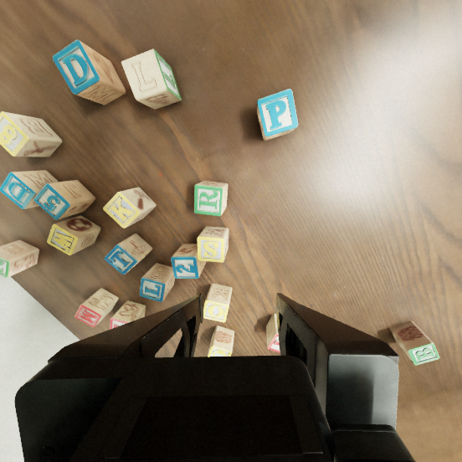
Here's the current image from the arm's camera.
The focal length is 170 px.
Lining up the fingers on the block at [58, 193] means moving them 19 cm to the left and 8 cm up.
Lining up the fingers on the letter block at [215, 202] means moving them 3 cm to the left and 7 cm up.
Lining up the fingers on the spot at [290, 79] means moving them 5 cm to the right and 19 cm up.
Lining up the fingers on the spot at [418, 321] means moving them 24 cm to the right and 10 cm down.
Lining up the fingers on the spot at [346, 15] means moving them 9 cm to the right and 23 cm up.
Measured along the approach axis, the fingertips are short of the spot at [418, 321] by 10 cm.
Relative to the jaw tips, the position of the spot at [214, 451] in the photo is lower.
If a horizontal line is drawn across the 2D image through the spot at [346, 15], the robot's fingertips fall below it.
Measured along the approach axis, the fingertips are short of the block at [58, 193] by 6 cm.
